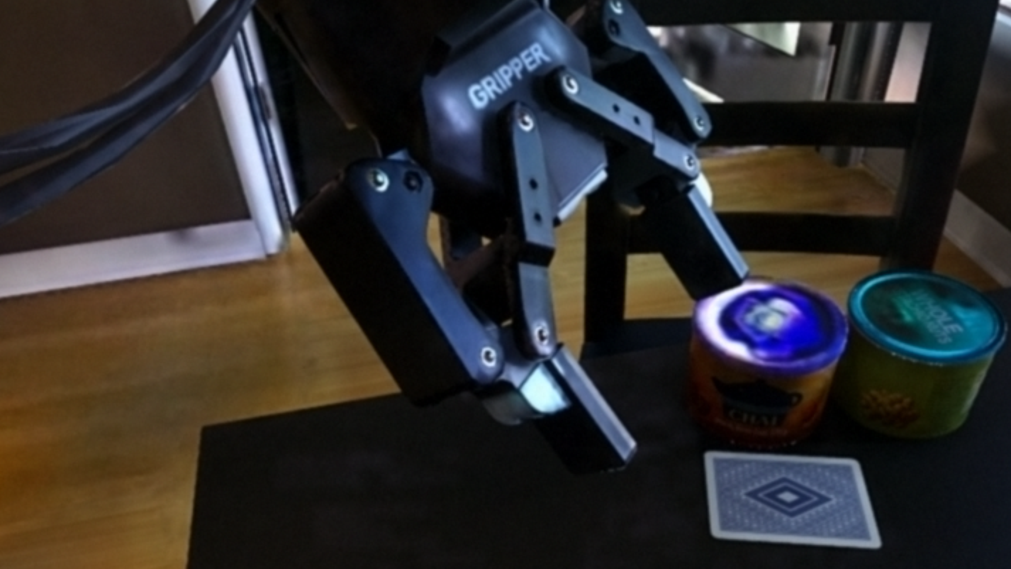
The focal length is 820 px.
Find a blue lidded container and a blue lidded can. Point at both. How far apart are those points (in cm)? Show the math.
Blue lidded container: at (769, 321), depth ≈ 47.8 cm
Blue lidded can: at (735, 406), depth ≈ 47.6 cm
Gap in the image plane ≈ 5.3 cm
Depth gap = 47.8 - 47.6 = 0.2 cm
Straight-line distance = sqrt(gap in the image plane^2 + depth gap^2) = sqrt(5.3^2 + 0.2^2) = 5.3 cm
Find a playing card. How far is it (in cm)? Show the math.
Position in the image: (772, 504)
Edges: (707, 495), (870, 504)
Size in pixels = sqrt((870 - 707)^2 + (504 - 495)^2) = 163 px
Actual size ≈ 8.8 cm
Distance from the camera = focal length * actual size / size in pixels = 820 * 8.8 / 163 = 44.3 cm
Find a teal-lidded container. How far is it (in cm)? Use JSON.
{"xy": [966, 318], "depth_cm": 47.4}
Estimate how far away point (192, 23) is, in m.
1.718
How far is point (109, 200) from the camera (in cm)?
192.3
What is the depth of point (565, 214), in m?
0.228
